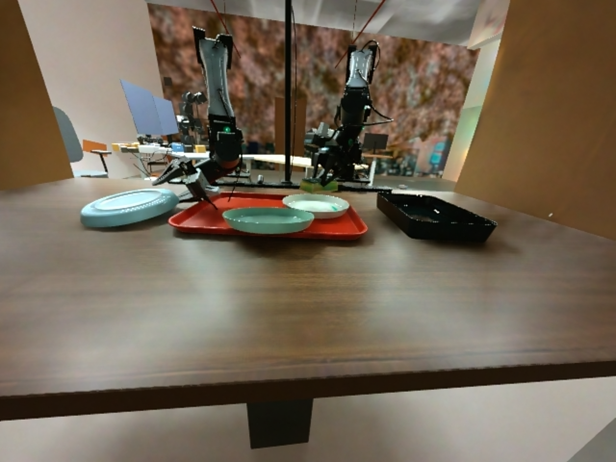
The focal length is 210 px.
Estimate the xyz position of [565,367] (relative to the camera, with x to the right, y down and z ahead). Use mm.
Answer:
(245, 130, 199)

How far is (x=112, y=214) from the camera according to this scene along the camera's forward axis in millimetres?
404

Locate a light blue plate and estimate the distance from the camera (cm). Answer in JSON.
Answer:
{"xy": [149, 208], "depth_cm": 43.4}

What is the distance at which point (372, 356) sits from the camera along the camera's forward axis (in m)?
0.19

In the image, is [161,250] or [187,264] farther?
[161,250]

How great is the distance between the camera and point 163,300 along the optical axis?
0.787ft

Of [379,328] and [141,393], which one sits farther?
[379,328]

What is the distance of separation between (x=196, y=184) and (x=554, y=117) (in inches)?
41.06

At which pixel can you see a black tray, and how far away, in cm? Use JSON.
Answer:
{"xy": [426, 218], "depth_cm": 55.0}

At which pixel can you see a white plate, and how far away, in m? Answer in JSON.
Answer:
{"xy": [318, 204], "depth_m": 0.631}

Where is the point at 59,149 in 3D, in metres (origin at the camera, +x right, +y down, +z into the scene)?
(-0.880, -0.288, 0.739)

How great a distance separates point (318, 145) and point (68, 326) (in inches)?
19.89

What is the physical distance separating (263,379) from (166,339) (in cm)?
10.1

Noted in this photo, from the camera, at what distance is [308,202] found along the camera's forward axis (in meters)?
0.65

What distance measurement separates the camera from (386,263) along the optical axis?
34.8cm

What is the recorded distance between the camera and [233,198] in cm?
64.9

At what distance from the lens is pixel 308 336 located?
0.680 ft

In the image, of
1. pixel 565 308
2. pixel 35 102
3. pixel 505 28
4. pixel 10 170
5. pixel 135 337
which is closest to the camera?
pixel 135 337

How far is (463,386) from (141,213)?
0.56 meters

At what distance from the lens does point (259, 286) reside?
0.27 m
